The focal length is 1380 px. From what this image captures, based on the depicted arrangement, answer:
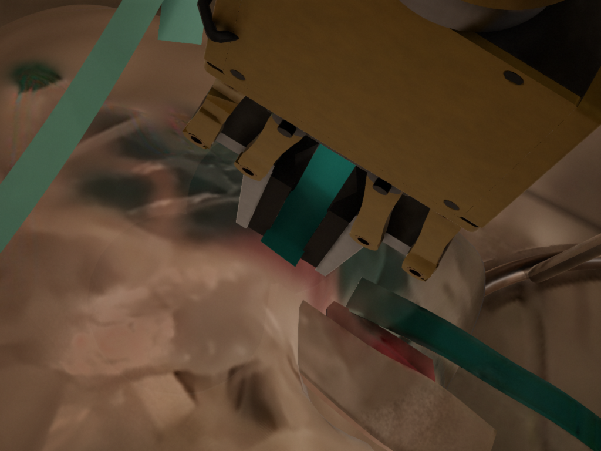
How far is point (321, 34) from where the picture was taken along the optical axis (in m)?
0.295

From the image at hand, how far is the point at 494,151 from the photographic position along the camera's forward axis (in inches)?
11.83

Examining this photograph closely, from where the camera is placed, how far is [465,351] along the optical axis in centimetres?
71.6

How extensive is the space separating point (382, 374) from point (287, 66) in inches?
15.62

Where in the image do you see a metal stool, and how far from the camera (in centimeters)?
(519,268), 82.4 centimeters

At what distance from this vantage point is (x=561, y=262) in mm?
774

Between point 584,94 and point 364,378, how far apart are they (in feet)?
1.442

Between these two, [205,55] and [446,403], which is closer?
[205,55]

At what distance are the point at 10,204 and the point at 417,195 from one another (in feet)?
0.654

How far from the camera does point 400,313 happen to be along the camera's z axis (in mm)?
711

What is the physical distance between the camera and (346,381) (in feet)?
2.238

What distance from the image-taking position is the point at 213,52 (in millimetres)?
337

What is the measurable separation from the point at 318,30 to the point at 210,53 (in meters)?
0.052

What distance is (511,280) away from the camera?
82.3 centimetres

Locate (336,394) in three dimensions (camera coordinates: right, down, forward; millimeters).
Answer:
(17, 83, 677)

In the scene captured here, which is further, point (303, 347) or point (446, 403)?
point (446, 403)

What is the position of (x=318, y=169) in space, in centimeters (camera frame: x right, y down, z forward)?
(0.7, -2.0, 49.1)

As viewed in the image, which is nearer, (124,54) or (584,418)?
(124,54)
